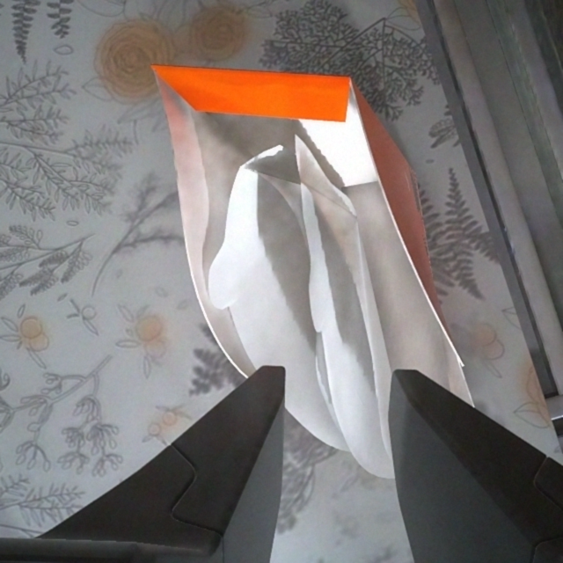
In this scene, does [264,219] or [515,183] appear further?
[515,183]

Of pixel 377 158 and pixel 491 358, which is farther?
pixel 491 358

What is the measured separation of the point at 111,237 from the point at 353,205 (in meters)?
0.116

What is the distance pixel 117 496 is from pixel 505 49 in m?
0.346

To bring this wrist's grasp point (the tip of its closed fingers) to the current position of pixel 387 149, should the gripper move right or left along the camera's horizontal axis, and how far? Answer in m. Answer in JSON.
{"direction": "right", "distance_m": 0.024}

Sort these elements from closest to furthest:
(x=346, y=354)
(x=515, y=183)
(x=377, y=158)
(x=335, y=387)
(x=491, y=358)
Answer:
(x=377, y=158), (x=335, y=387), (x=346, y=354), (x=491, y=358), (x=515, y=183)

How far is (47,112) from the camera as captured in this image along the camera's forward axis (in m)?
0.301

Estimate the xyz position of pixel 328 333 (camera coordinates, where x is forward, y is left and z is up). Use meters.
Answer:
(0.194, -0.015, -0.016)

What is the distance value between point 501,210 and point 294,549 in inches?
7.41

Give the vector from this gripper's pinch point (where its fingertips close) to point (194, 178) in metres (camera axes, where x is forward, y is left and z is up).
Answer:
(0.070, 0.034, 0.050)

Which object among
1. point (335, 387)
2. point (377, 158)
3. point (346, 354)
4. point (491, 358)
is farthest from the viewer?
point (491, 358)

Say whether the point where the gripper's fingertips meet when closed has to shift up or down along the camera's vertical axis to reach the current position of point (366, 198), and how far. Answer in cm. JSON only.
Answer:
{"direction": "up", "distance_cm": 5.8}

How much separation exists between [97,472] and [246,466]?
0.253 metres

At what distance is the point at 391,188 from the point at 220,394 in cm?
15.1

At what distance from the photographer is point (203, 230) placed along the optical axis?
0.593 ft

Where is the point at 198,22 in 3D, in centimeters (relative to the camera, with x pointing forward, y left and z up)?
(29.6, 4.0, 12.4)

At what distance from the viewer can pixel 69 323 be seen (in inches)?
11.73

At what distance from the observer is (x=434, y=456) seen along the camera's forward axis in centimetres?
8.0

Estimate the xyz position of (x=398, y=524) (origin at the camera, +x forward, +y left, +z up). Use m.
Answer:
(0.284, -0.054, -0.111)

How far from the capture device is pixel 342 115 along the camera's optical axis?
16.6cm

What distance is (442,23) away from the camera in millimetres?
304

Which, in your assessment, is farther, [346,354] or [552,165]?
[552,165]

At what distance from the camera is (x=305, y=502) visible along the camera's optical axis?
0.943ft

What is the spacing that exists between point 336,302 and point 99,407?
0.473 feet

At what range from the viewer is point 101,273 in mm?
297

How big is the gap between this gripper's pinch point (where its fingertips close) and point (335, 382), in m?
0.094

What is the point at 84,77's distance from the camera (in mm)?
300
